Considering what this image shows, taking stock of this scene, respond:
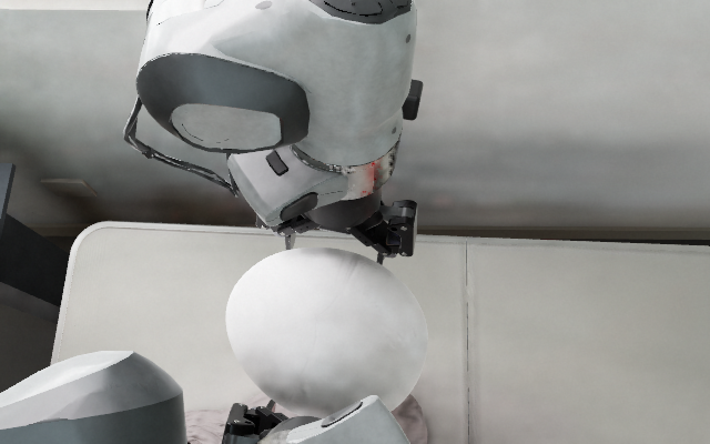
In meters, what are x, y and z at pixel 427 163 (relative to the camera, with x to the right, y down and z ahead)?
(0.143, -0.114, 1.277)

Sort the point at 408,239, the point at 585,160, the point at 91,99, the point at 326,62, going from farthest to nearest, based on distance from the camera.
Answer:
the point at 585,160
the point at 91,99
the point at 408,239
the point at 326,62

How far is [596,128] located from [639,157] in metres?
0.18

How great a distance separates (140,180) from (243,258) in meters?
0.50

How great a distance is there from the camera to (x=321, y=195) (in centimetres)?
48.2

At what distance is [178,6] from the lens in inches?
15.69

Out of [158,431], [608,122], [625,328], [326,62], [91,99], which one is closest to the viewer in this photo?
[158,431]

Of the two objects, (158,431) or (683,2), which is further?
(683,2)

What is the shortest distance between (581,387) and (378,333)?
50.0cm

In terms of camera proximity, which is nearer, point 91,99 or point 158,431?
point 158,431

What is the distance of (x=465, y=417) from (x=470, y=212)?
0.72 m

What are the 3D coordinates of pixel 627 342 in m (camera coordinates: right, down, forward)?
(0.395, 0.175, 0.943)

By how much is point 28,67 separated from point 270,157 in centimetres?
64.4

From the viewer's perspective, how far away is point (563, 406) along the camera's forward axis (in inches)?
36.08

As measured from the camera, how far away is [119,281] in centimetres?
95.6

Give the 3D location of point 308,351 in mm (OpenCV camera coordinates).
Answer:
(-38, 108, 542)

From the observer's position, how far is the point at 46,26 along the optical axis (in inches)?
33.42

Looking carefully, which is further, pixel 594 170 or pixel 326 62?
pixel 594 170

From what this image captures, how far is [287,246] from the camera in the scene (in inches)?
25.64

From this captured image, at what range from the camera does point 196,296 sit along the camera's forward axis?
37.51 inches

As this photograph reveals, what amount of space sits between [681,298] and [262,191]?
749 millimetres

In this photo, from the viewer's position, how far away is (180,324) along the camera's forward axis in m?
0.94

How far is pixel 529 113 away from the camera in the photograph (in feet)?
3.54
